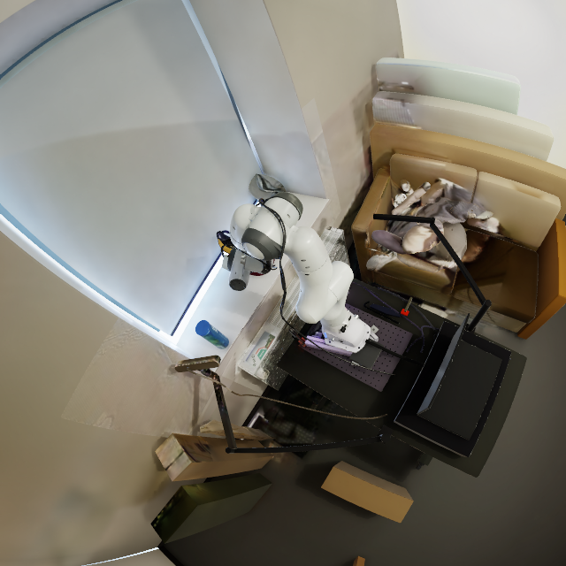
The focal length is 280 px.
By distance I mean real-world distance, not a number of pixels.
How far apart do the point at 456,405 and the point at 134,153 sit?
5.550 ft

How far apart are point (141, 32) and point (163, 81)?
0.282 m

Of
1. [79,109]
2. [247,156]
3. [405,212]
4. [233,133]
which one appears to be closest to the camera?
[79,109]

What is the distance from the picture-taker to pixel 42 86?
1.940 feet

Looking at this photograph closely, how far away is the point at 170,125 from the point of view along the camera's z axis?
113.0 cm

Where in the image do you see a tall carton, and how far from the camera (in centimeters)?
(198, 459), 97.6 centimeters

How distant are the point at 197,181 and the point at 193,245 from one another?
0.345 metres

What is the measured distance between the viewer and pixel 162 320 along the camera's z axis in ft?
4.658

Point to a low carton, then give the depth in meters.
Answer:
(368, 493), 1.123 meters

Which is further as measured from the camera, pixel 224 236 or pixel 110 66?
pixel 224 236

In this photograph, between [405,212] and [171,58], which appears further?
[405,212]

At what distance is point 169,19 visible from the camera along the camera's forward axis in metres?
0.843

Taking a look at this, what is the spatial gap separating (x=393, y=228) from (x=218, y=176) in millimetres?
1231

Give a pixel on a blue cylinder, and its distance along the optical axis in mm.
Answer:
(215, 333), 1292 mm

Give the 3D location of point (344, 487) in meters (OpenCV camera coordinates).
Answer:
(0.318, 1.058, 1.175)

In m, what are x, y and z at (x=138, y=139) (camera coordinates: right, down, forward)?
(-0.638, -0.634, 1.025)

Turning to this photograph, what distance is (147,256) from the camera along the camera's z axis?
4.110 feet

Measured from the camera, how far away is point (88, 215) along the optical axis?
0.956 meters

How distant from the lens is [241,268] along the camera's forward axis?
1120 mm

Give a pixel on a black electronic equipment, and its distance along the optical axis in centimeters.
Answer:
(460,368), 94.9 centimeters

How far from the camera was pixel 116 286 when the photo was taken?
114.8cm

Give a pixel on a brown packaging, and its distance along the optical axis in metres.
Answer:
(248, 433), 1.453 metres
